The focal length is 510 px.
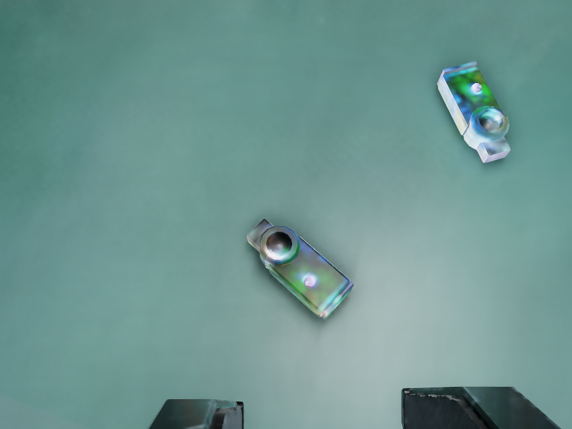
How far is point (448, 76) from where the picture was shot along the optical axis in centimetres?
16.8

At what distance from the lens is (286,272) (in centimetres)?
14.4

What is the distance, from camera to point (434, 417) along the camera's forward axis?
68 mm

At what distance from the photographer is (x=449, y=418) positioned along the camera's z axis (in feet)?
0.202

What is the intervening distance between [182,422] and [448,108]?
0.145m

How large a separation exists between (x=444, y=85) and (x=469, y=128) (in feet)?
0.058

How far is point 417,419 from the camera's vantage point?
0.077 meters

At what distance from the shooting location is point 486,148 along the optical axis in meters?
0.160

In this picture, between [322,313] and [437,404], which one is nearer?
[437,404]

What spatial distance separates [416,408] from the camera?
0.077 m

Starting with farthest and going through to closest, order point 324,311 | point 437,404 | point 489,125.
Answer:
1. point 489,125
2. point 324,311
3. point 437,404

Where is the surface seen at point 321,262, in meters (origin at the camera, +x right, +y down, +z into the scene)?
(0.010, 0.014, 0.145)

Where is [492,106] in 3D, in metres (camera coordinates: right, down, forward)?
(0.066, -0.035, 0.164)

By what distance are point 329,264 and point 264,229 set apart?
0.071 ft

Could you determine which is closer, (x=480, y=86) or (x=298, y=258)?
(x=298, y=258)

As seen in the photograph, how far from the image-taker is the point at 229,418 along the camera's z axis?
63 millimetres
